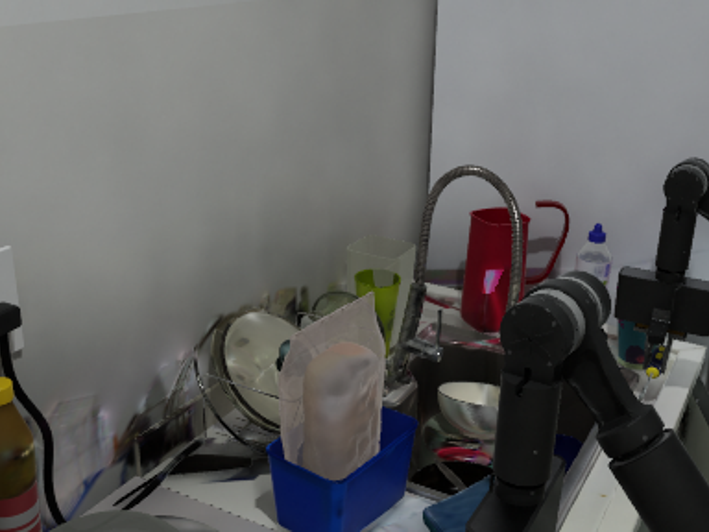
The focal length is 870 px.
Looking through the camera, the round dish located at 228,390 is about 1243mm away.
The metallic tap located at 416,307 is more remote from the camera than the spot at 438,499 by 247mm.
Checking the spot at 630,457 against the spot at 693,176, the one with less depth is the spot at 630,457.
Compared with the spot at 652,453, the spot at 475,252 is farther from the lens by 929mm.
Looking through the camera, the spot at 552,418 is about 683mm away.
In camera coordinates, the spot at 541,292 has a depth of 690mm.
